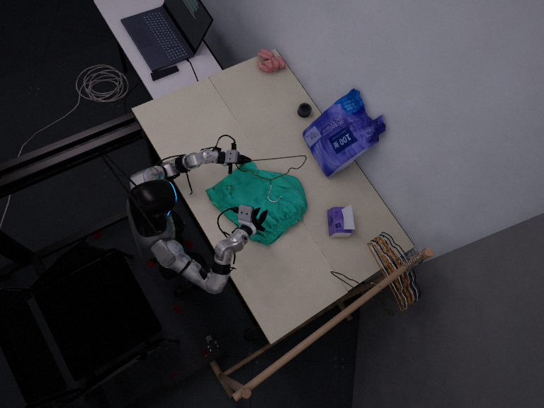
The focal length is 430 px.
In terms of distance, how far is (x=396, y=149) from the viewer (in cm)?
174.5

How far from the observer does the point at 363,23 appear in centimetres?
156.8

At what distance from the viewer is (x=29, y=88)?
8.891 ft

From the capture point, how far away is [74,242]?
234.1 centimetres

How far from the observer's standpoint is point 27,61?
2773 millimetres

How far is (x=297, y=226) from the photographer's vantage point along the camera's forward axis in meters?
1.882

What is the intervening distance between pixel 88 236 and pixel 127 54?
1.008 meters

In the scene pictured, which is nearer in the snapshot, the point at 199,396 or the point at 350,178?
the point at 350,178

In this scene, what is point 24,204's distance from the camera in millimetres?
2465

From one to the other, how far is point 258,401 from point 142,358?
840 mm

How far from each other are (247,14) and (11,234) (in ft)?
5.863

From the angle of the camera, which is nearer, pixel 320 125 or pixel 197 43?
pixel 320 125

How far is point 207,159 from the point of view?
1632 mm

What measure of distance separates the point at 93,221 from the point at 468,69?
210.6 centimetres

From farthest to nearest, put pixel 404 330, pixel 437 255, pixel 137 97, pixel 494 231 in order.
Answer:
1. pixel 137 97
2. pixel 404 330
3. pixel 437 255
4. pixel 494 231

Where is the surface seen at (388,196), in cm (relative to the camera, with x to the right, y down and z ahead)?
(53.3, -3.4, 195.1)

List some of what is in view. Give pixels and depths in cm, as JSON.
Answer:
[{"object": "large purple tissue package", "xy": [329, 139], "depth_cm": 188.1}, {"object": "pink cloth", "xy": [271, 62], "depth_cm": 208.3}, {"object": "wooden clothes rack", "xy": [240, 389], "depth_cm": 132.2}, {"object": "laptop", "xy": [181, 35], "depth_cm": 230.1}, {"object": "small purple tissue pack", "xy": [338, 222], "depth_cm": 185.4}, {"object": "black chair", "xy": [94, 319], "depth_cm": 190.5}]

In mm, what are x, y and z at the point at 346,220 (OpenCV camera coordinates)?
(321, 72, 1848)
